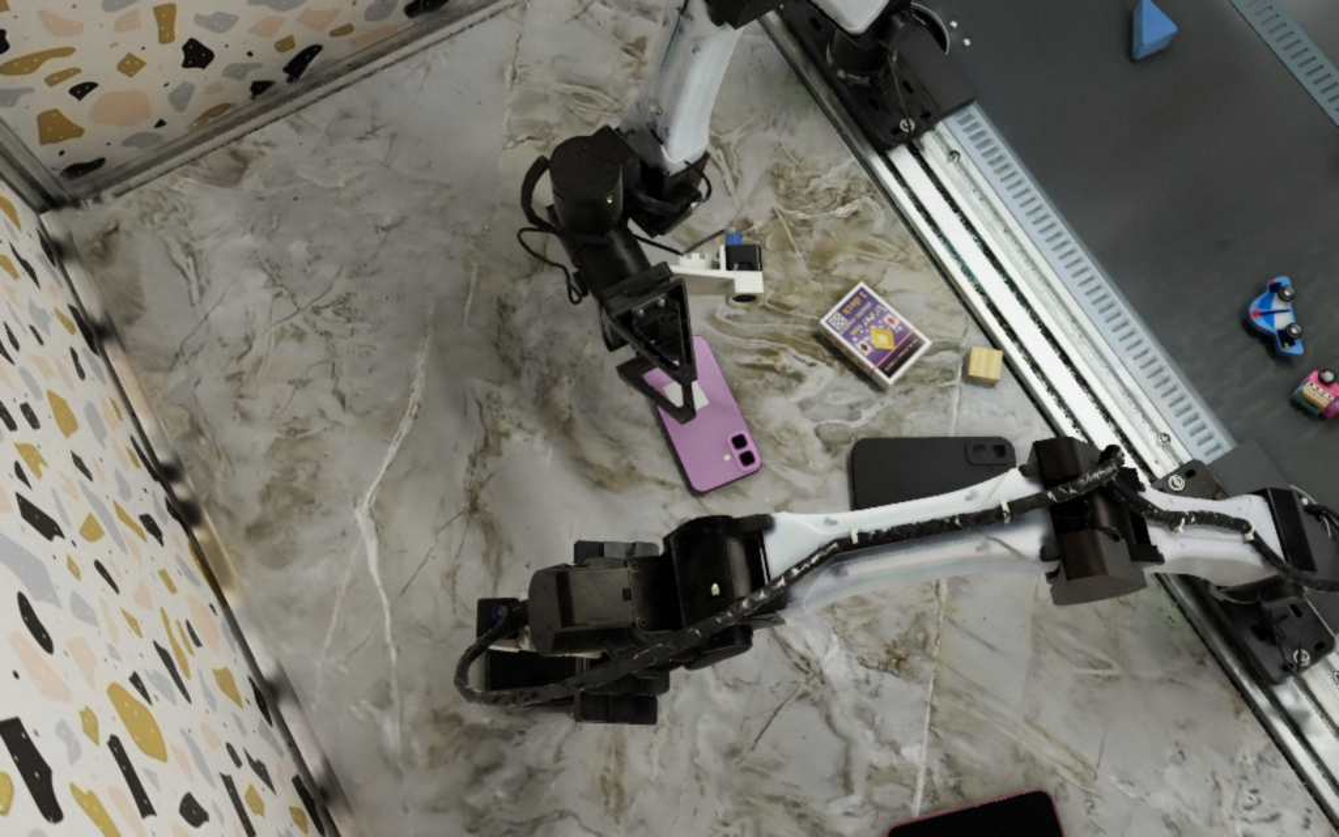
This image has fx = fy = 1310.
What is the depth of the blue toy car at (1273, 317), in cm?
129.2
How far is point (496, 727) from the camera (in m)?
1.14
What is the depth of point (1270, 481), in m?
1.20
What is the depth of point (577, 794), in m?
1.12
